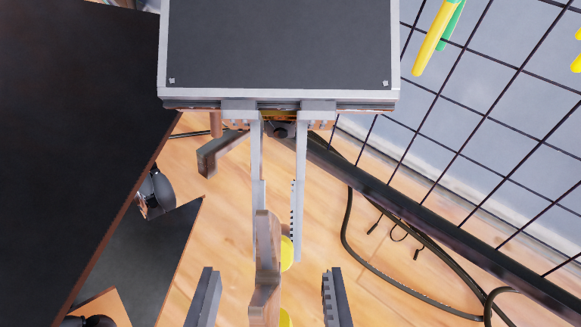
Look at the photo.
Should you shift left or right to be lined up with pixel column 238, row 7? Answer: Left
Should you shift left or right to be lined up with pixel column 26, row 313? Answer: Left
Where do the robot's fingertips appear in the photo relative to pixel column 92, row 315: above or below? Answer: Above
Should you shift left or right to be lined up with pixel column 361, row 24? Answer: Right
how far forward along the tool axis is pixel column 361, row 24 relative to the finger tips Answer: 14.1 centimeters
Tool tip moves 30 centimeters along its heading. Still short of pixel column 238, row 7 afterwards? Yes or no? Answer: No
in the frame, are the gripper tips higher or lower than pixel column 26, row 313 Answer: Higher
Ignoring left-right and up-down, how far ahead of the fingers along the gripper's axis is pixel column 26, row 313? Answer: 1.5 centimeters
